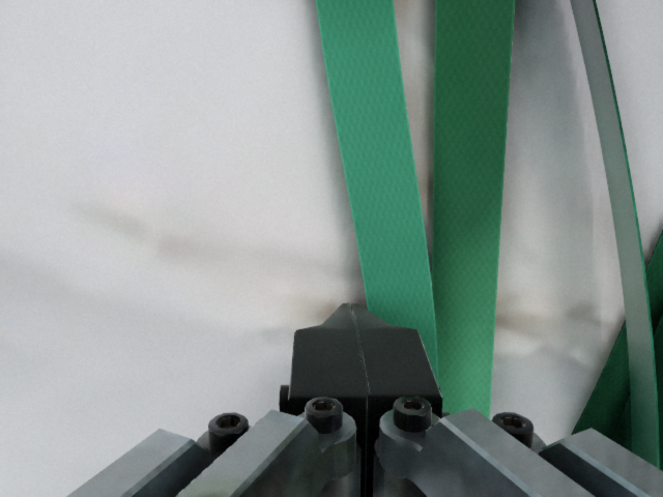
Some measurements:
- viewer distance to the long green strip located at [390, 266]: 0.130m
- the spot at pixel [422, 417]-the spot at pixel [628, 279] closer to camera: the spot at pixel [422, 417]
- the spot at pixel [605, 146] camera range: 0.122m
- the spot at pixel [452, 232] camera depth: 0.133m
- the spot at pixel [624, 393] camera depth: 0.150m
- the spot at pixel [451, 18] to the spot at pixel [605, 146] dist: 0.045m
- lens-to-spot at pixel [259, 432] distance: 0.063m
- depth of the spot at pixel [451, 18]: 0.115m
